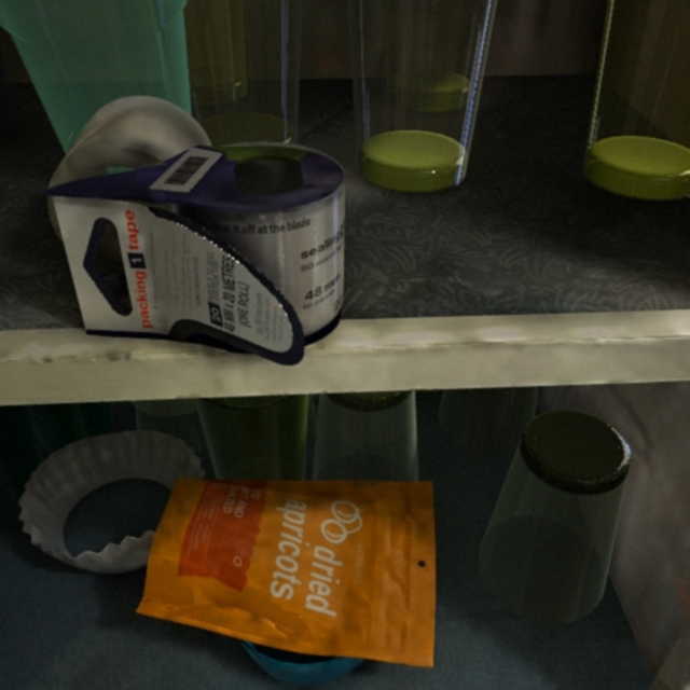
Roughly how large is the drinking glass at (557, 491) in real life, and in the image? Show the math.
Real size ≈ 15.2 cm
Edges: (531, 619), (574, 409)
Size in the image = √((574 - 531)² + (619 - 409)²) = 214 px
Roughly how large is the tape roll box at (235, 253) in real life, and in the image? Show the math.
Real size ≈ 9.1 cm
Edges: (66, 253), (343, 253)
Size in the image = 343 - 66 = 277 px
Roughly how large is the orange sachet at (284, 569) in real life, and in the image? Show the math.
Real size ≈ 18.2 cm
Edges: (147, 565), (435, 574)
Size in the image = √((435 - 147)² + (574 - 565)²) = 288 px
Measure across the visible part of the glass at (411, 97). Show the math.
Real size ≈ 5.9 cm
Edges: (353, 97), (479, 97)
Size in the image = 479 - 353 = 126 px
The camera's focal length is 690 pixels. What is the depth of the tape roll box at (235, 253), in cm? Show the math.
Distance from the camera = focal length × real size / size in the image = 690 × 9.1 / 277 = 22.7 cm
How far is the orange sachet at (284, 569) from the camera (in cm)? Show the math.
Distance from the camera = focal length × real size / size in the image = 690 × 18.2 / 288 = 43.6 cm
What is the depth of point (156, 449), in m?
0.570
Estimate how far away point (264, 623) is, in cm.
41.6
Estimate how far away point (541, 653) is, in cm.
46.3
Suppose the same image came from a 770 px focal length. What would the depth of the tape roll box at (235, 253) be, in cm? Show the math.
Distance from the camera = focal length × real size / size in the image = 770 × 9.1 / 277 = 25.3 cm
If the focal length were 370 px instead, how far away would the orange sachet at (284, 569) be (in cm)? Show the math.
Distance from the camera = focal length × real size / size in the image = 370 × 18.2 / 288 = 23.4 cm
